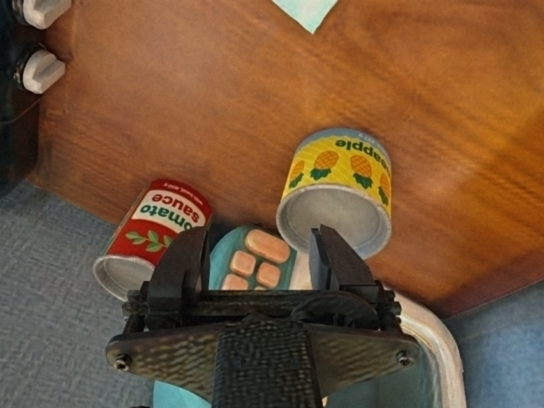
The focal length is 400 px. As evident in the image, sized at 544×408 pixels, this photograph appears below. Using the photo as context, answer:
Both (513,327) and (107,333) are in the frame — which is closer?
(107,333)

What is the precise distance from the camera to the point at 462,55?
8.31 inches

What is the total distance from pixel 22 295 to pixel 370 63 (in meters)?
0.316

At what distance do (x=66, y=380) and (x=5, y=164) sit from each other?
0.171m

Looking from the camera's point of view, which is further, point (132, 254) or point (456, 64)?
point (132, 254)

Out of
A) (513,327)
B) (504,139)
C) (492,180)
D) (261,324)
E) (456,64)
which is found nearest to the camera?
(261,324)

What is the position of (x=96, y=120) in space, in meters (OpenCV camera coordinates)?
(-0.132, -0.063, 0.293)

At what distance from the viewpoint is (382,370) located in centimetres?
13.4

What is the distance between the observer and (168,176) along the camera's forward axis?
0.319 metres

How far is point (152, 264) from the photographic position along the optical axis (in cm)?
26.3

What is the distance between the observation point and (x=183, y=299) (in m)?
0.140

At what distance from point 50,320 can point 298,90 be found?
26.7 centimetres

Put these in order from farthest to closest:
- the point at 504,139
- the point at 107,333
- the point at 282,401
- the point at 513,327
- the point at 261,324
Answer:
the point at 513,327 > the point at 107,333 > the point at 504,139 > the point at 261,324 > the point at 282,401

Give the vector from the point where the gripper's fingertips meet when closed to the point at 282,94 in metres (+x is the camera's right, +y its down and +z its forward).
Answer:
(0.012, -0.087, 0.060)

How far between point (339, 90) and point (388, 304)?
0.138 meters

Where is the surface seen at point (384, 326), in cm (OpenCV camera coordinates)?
(3.9, 4.3, 14.1)

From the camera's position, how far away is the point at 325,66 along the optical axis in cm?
22.9

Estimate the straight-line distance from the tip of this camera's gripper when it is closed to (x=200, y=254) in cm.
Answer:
3.7

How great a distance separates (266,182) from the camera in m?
0.300

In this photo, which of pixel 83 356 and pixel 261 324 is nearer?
pixel 261 324

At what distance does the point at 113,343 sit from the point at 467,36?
211mm

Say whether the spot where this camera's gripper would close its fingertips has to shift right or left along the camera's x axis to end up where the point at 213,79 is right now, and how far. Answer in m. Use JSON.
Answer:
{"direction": "left", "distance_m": 0.031}

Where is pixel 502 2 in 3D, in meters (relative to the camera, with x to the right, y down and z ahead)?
(0.107, -0.093, 0.191)

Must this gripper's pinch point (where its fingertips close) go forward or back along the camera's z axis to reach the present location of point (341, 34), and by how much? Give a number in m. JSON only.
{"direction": "forward", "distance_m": 0.028}

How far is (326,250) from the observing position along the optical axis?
0.528 feet

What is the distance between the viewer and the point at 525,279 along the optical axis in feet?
1.030

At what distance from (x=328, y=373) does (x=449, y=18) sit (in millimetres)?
175
